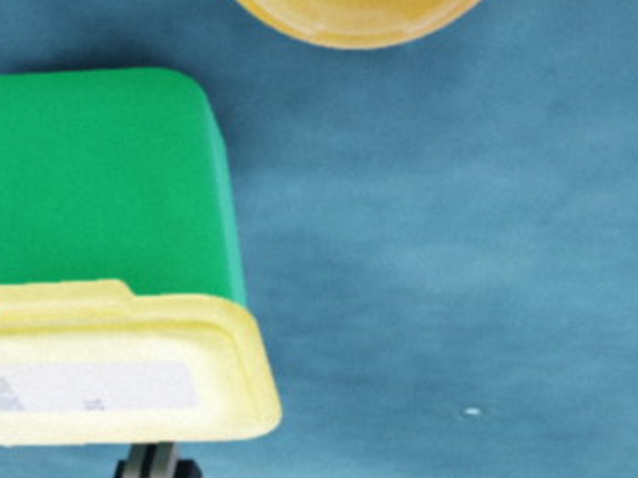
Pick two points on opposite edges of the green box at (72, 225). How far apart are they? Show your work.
Physical size: about 9.8 cm
Opposite edges: (66, 71), (82, 443)
Size in the image = sqrt((82 - 66)^2 + (443 - 71)^2) = 372 px
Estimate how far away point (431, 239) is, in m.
0.363
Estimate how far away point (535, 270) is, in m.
0.374
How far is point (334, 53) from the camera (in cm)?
29.7
